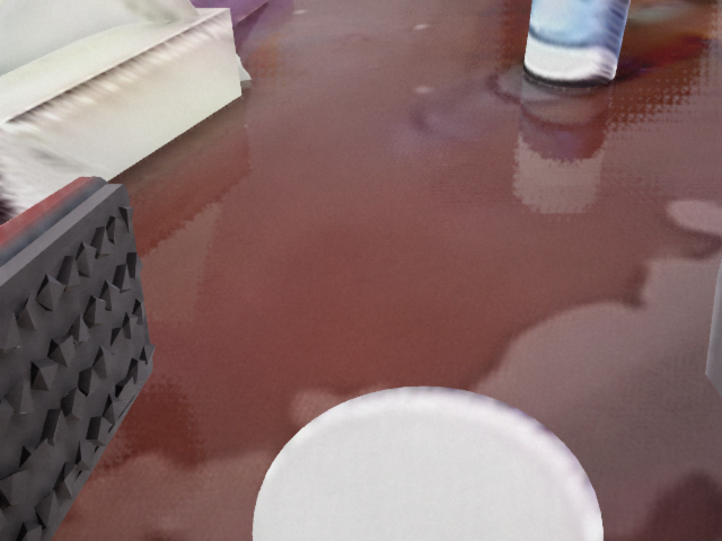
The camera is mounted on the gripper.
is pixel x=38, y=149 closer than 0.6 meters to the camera Yes
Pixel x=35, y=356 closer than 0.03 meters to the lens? No
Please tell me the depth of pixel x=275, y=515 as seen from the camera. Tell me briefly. That's 0.084 meters.
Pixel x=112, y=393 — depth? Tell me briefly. It's about 0.083 meters away.
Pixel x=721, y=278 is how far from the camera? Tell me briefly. 0.088 meters.
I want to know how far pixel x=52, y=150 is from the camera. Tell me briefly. Depth: 0.274 meters.
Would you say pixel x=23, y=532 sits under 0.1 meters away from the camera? Yes
